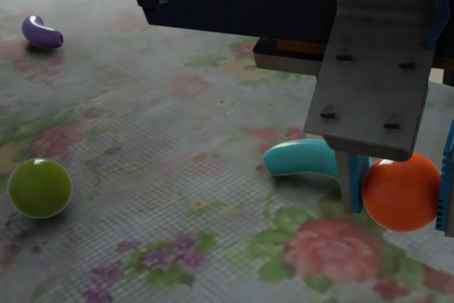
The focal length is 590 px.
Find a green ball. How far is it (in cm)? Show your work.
Position in the image: (32, 177)
Endpoints: (18, 166), (61, 210)
Span in pixels = √((61 - 18)² + (210 - 166)²) = 62 px
True span ≈ 3.2 cm
Distance = focal length × true span / span in pixels = 590 × 3.2 / 62 = 30.5 cm
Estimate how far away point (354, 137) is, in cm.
14.5
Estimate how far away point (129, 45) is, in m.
0.53
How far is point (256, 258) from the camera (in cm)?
28.8
